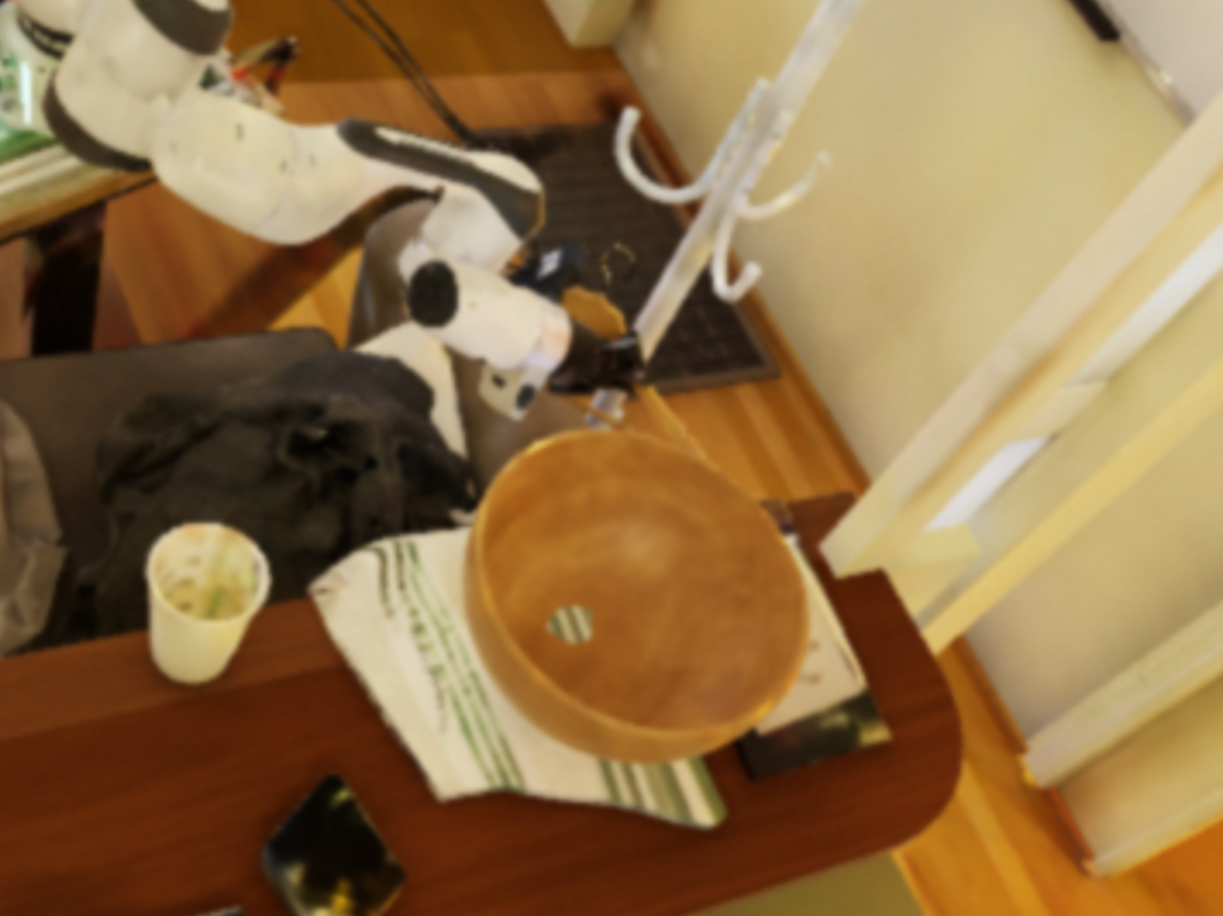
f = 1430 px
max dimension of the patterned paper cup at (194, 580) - 4.7 inches
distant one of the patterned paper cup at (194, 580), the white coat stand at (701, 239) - the white coat stand
